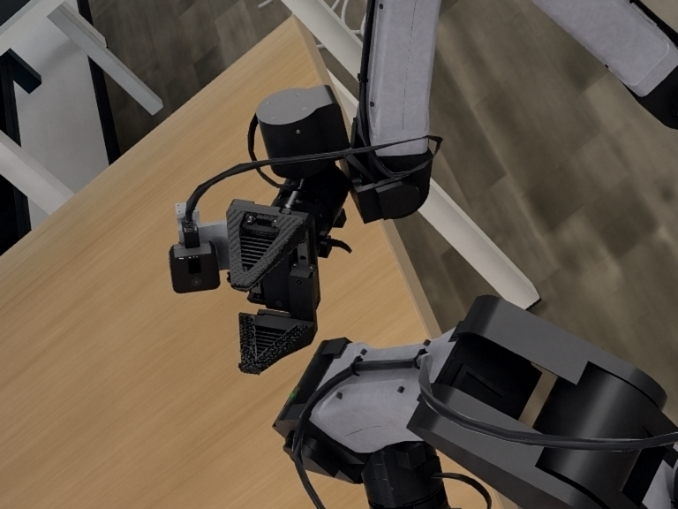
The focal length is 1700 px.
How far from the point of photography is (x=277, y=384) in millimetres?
2200

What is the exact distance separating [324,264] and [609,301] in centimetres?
89.0

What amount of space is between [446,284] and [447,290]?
0.02 m

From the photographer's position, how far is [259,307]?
2332 millimetres

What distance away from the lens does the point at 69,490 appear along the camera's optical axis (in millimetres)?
2356

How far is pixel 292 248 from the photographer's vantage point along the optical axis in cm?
139.5

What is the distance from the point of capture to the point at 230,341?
2325 mm

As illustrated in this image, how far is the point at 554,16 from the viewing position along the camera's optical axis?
4.788 ft

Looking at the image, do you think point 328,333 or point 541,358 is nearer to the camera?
point 541,358

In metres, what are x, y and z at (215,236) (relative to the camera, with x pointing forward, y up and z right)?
(1.478, 0.016, -0.107)

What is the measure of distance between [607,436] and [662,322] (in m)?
2.00

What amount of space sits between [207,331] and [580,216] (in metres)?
1.07

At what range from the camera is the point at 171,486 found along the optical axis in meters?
2.21

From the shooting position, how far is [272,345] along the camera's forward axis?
144.7cm

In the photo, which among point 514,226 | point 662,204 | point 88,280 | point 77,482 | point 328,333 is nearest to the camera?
point 328,333

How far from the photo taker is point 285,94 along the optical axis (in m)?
1.49

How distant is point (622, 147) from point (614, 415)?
2.35 m

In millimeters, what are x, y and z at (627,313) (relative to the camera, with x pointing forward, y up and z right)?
(2981, -103, 506)

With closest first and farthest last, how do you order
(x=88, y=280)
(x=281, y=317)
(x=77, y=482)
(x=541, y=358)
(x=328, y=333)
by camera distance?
(x=541, y=358), (x=281, y=317), (x=328, y=333), (x=77, y=482), (x=88, y=280)

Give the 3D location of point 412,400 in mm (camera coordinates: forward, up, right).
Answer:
(997, -86, 43)

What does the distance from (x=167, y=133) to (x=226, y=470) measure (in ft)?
2.65

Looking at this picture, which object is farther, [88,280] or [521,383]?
[88,280]

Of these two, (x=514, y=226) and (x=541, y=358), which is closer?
(x=541, y=358)
